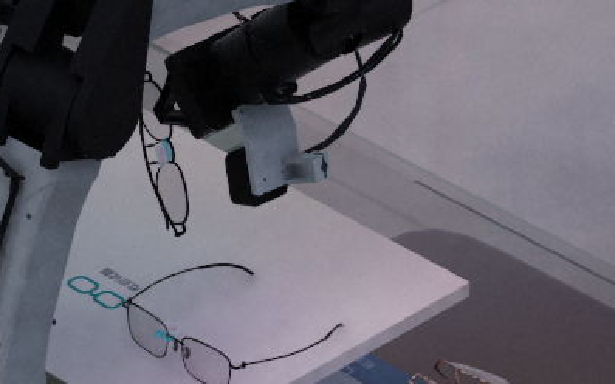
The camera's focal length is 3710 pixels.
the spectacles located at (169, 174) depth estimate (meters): 2.92
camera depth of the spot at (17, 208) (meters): 2.58
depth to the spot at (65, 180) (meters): 2.57
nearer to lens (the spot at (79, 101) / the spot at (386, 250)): spot at (79, 101)
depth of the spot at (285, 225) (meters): 3.12
